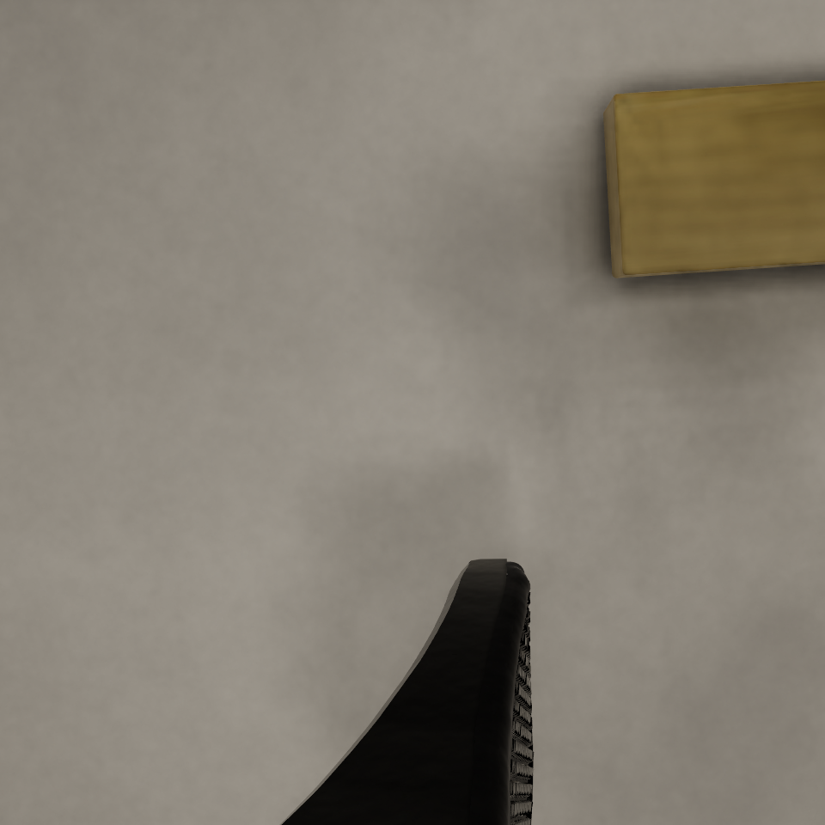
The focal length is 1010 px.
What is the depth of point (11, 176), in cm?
17.0
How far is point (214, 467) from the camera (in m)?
0.175
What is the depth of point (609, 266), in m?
0.173
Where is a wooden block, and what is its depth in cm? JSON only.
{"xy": [821, 189], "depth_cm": 15.9}
